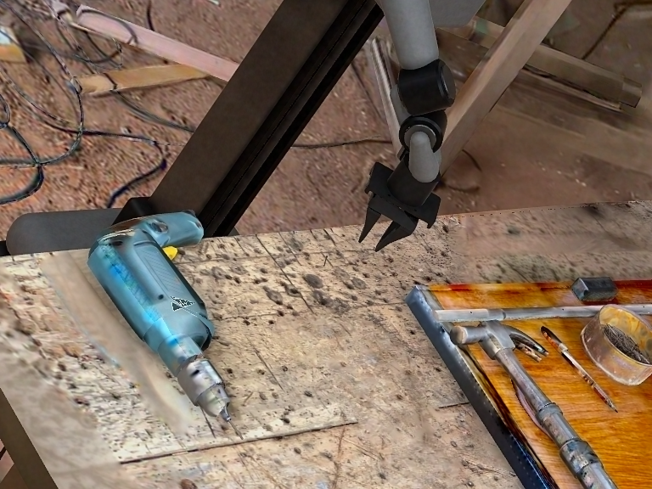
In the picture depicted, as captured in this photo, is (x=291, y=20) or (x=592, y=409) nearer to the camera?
(x=592, y=409)

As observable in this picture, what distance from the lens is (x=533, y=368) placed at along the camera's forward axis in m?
3.233

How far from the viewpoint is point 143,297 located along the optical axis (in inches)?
112.07

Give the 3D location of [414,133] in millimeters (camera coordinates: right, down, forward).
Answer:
(114, -143, 3050)

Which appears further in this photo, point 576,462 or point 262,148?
point 262,148

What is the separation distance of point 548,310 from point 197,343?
68.0cm

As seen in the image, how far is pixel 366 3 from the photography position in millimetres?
3655

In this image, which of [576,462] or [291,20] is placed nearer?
[576,462]

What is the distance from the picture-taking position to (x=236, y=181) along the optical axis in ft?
12.612

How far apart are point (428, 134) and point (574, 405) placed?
44.8cm

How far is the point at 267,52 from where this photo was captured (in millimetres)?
3748

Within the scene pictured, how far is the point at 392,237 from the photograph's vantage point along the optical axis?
3.151 metres

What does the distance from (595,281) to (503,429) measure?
0.410 m

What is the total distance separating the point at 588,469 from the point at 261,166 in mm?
1011

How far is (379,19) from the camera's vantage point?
3694 mm

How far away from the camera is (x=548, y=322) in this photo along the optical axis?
3334 mm

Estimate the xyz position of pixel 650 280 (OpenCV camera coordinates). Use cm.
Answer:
(48.9, 5.4, 356.8)
